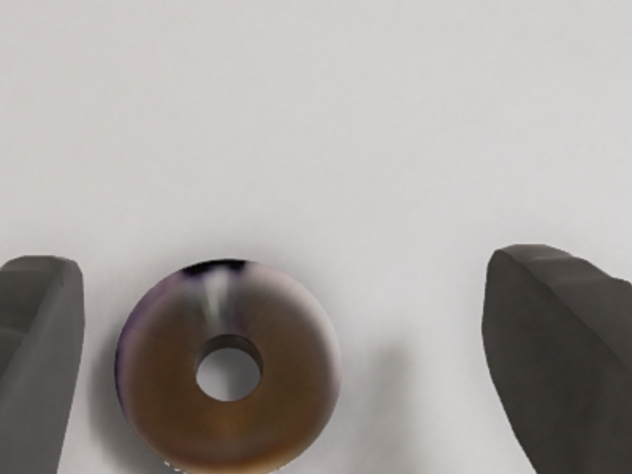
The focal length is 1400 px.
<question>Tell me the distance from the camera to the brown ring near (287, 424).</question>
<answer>approximately 0.128 m</answer>
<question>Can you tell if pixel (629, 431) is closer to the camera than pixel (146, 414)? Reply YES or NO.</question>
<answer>YES</answer>
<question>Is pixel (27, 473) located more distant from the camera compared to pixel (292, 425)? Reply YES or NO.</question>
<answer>NO</answer>
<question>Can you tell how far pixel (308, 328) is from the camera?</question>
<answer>approximately 0.131 m</answer>
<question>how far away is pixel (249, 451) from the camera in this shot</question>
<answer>approximately 0.128 m</answer>
